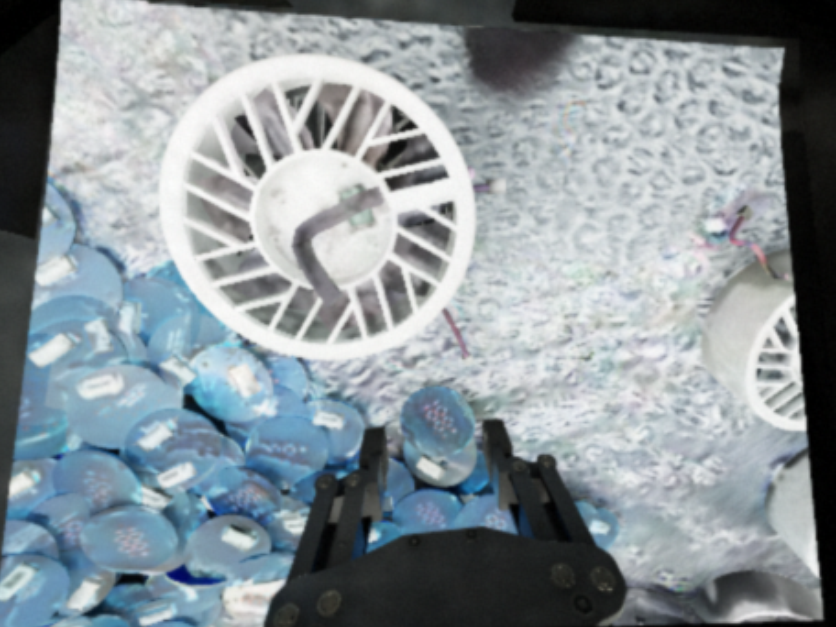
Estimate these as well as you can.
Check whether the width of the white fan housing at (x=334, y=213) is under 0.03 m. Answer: No
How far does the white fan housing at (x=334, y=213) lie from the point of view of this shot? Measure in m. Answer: 0.096 m
